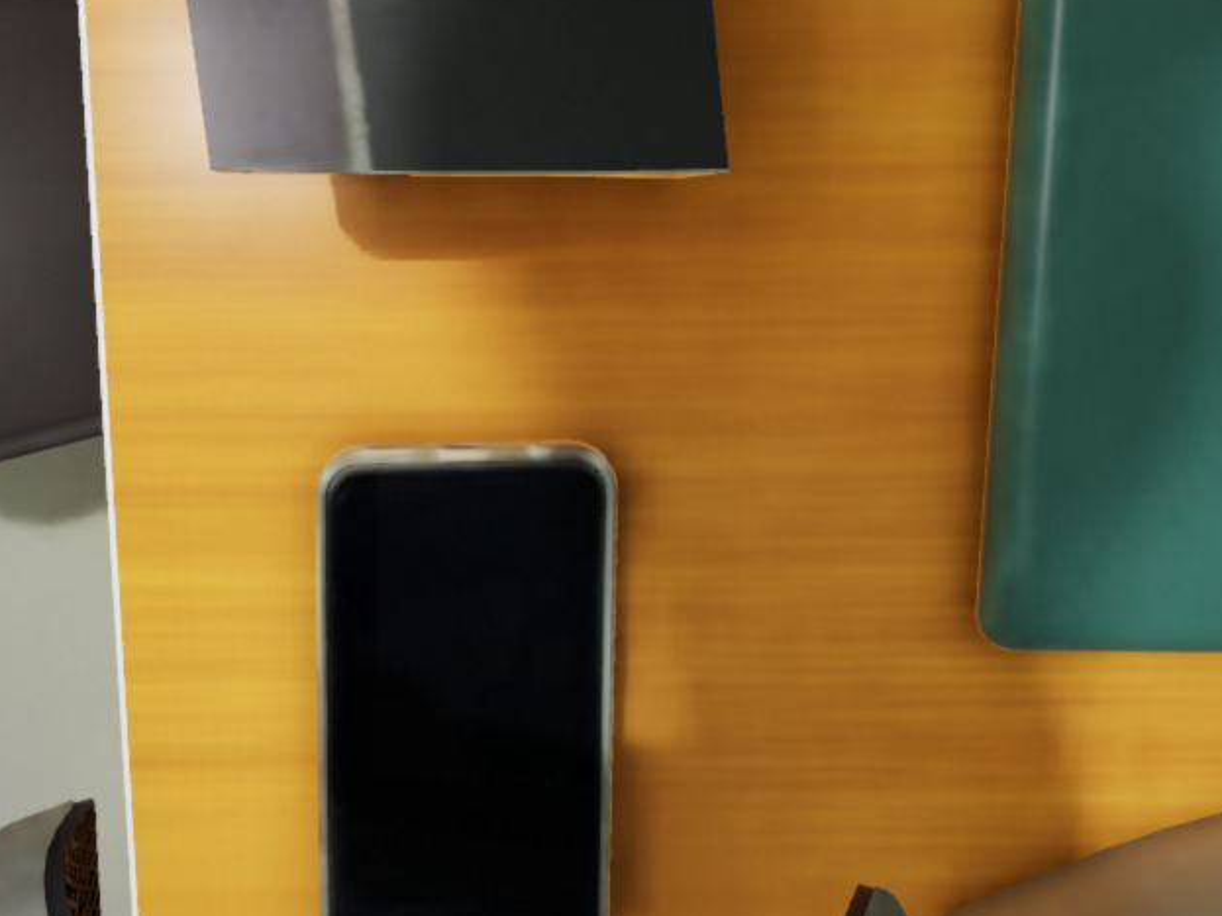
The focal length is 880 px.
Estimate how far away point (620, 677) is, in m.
0.245
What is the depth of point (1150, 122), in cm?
21.2
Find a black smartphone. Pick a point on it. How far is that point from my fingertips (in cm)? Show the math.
Where the fingertips would meet: at (472, 862), depth ≈ 15.7 cm
Black smartphone: at (432, 716), depth ≈ 23.0 cm
Forward = object depth - fingertip depth = 23.0 - 15.7 = 7.3 cm
Right of the fingertips ≈ -1.1 cm
Down from the fingertips ≈ 0.4 cm
Straight-line distance = √(forward² + right² + down²) = √(7.3² + (-1.1)² + 0.4²) = 7.4 cm
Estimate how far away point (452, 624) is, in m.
0.228
